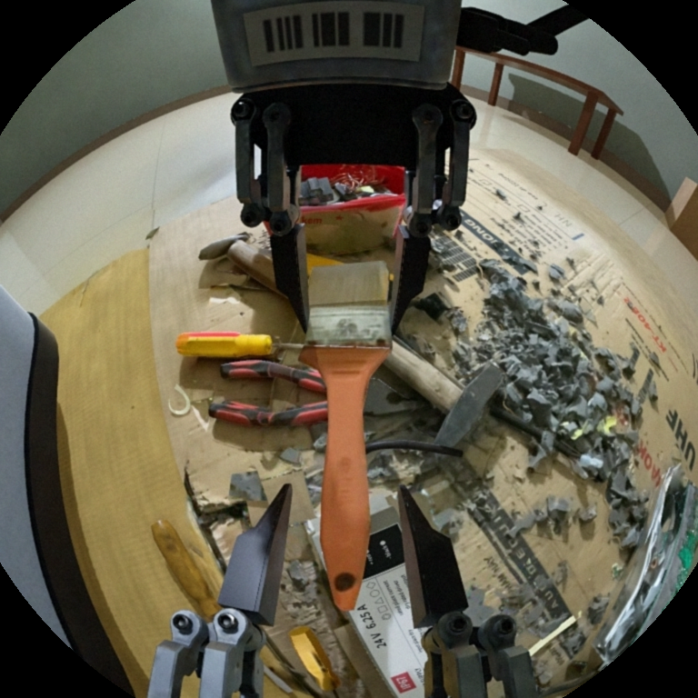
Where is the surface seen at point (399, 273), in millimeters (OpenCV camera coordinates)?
(23, -34, 123)

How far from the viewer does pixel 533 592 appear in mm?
143

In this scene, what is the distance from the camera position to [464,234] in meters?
0.372

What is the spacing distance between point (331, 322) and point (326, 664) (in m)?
0.257

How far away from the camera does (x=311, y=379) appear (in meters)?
0.243

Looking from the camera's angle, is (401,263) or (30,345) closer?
(401,263)

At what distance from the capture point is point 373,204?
275 millimetres

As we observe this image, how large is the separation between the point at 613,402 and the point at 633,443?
6.3cm

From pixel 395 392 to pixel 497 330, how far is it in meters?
0.146

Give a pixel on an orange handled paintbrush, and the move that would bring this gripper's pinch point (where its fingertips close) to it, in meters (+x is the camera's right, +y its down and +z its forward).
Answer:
[361, 300], offset (0.009, -0.086, 0.050)

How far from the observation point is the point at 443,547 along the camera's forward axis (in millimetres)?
70

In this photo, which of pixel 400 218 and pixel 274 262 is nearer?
pixel 274 262

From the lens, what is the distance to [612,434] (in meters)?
0.206

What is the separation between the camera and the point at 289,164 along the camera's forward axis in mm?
90

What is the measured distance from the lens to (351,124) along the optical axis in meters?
0.079

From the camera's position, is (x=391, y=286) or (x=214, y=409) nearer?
(x=214, y=409)

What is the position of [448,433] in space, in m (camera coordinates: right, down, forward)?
(0.081, 0.068, 0.212)

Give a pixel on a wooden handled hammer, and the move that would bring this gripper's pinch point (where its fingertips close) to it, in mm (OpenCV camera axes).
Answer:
(440,390), offset (78, -24, 117)

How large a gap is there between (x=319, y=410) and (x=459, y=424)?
0.116 m
